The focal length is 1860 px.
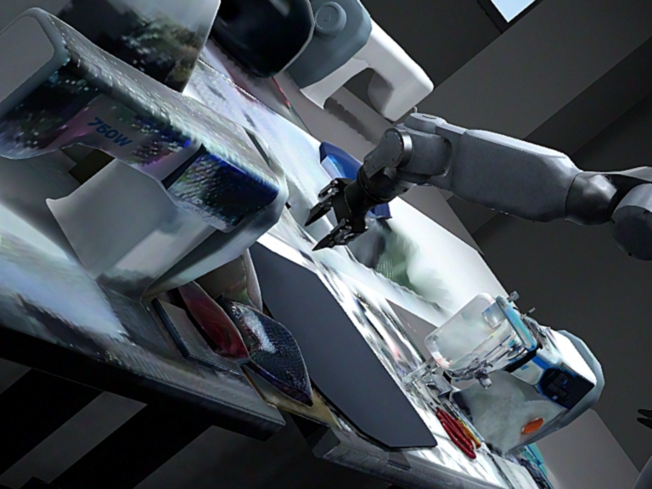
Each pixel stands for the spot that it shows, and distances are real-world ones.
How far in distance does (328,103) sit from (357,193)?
1793 millimetres

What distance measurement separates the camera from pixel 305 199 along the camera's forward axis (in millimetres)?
3536

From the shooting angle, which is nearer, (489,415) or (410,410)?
(410,410)

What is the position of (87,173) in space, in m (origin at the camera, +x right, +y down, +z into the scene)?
(-0.304, -0.090, 2.378)

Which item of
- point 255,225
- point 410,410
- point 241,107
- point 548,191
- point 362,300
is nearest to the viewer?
point 255,225

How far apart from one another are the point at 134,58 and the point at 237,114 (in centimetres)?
121.1

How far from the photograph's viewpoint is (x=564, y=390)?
3.35 meters

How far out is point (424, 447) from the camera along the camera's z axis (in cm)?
297.3

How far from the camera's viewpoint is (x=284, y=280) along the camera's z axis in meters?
2.90

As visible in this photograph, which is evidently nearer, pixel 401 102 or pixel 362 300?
pixel 362 300

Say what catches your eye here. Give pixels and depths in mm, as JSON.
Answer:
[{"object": "red handled scissors", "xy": [453, 432], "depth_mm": 3198}]

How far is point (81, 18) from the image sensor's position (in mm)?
2312

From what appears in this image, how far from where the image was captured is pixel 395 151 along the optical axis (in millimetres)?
2647

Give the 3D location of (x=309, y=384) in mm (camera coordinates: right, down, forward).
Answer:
(-23, 190, 2535)

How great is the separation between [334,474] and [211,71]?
3.392 feet

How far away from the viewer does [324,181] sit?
381.6 cm

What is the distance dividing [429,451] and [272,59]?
3.817 ft

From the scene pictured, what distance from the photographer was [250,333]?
2458 millimetres
